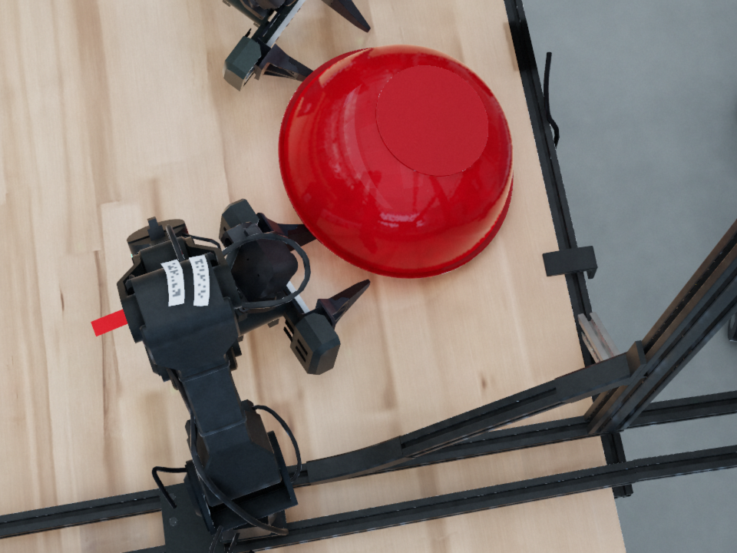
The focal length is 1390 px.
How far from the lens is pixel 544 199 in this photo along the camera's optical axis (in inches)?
58.34

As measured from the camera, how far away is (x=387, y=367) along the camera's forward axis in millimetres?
1418

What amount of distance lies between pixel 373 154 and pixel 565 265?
254 millimetres

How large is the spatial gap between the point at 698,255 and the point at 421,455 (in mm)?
1167

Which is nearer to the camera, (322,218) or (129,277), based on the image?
(129,277)

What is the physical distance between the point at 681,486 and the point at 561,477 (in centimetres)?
97.1

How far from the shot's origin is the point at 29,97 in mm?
1503

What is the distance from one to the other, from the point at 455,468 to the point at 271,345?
0.225 metres

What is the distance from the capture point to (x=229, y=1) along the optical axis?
1454mm

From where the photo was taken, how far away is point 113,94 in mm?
1507

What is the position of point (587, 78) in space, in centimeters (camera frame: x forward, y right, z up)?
(250.3, 39.3, 35.5)

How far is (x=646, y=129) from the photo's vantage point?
2.474 m

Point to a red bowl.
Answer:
[443,152]

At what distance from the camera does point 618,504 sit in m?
2.260

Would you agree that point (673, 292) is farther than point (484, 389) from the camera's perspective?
Yes

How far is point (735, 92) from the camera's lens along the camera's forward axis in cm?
250.2

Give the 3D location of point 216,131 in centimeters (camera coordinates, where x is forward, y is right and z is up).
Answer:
(149.6, -16.4, 15.6)

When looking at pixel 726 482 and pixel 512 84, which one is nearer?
pixel 512 84
